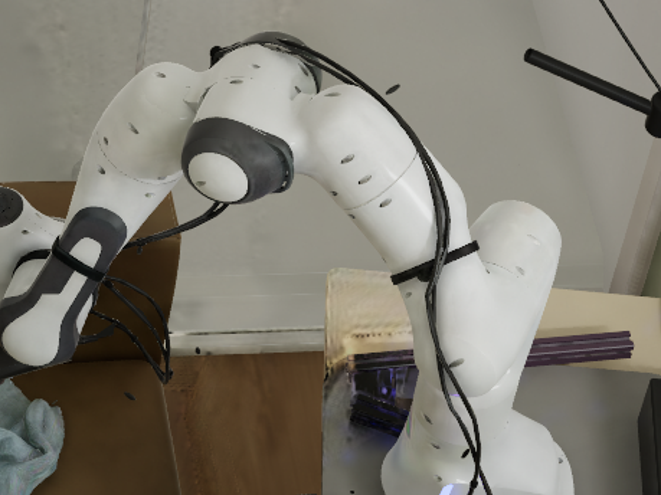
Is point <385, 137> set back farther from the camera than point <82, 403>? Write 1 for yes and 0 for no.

0

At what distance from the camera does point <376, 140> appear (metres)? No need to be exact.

around 3.6 metres

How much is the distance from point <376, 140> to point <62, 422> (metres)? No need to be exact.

around 0.9 metres

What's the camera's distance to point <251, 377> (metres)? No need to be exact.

around 5.1 metres

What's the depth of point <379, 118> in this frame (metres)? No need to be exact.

around 3.6 metres

